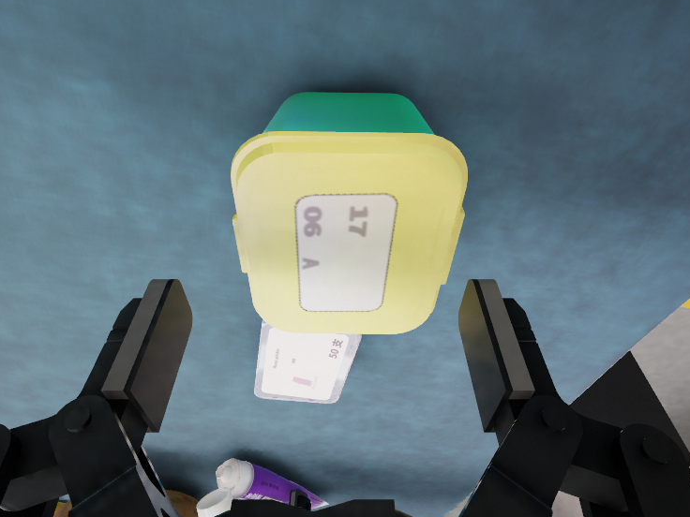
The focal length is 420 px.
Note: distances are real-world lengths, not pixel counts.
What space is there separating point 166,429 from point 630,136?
16.25 inches

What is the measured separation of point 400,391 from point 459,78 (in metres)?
0.249

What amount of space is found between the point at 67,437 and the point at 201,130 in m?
0.139

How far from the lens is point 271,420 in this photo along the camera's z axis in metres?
0.378

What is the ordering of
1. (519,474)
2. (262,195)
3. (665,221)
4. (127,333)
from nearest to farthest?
(519,474) < (127,333) < (262,195) < (665,221)

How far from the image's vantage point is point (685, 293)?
0.863 feet

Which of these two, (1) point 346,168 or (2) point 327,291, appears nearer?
(1) point 346,168

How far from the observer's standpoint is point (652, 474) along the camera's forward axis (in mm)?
83

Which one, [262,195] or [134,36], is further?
[134,36]

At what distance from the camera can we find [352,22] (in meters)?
0.160

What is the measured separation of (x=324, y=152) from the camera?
124 millimetres

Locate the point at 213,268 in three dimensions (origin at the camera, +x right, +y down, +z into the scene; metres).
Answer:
(-0.077, 0.006, 0.249)

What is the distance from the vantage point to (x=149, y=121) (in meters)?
0.187

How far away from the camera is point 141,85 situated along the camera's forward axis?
0.176 m

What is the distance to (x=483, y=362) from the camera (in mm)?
113

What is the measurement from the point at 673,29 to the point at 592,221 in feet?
0.304

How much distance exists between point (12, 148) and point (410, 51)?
0.185 metres

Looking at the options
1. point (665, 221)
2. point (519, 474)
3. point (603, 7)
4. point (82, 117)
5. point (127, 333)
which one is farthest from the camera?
point (665, 221)

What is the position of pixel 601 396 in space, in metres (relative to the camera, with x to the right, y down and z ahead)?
(0.301, 0.162, 0.502)

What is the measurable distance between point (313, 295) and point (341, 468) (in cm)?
35.5

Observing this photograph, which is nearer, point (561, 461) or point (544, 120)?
point (561, 461)

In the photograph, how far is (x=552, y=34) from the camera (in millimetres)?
163

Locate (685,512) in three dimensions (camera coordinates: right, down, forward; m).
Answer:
(0.062, 0.047, 0.079)
